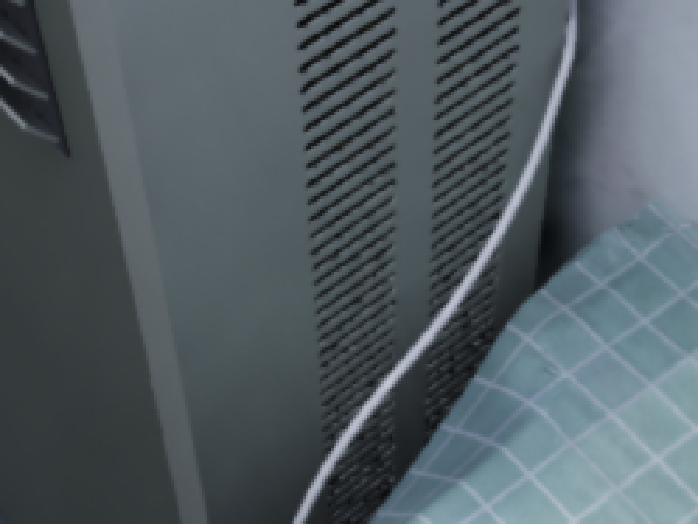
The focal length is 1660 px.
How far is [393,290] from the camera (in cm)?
117.0

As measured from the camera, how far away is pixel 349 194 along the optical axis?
1068 millimetres

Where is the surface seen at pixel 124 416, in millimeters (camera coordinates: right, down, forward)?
(-165, 113, 1221)

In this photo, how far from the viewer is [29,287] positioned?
1232 millimetres

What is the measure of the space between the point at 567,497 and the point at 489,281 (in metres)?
0.199

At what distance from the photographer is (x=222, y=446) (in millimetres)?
1142

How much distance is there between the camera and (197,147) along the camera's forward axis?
904 mm

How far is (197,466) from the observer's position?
1.135 m

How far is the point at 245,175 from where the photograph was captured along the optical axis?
952 millimetres

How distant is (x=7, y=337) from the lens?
139.8cm

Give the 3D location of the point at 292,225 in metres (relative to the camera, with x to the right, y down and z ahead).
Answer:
(-0.034, -0.022, 1.021)

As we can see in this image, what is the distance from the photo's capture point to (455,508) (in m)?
1.139

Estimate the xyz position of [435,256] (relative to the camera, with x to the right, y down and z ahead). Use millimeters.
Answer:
(63, -4, 1191)
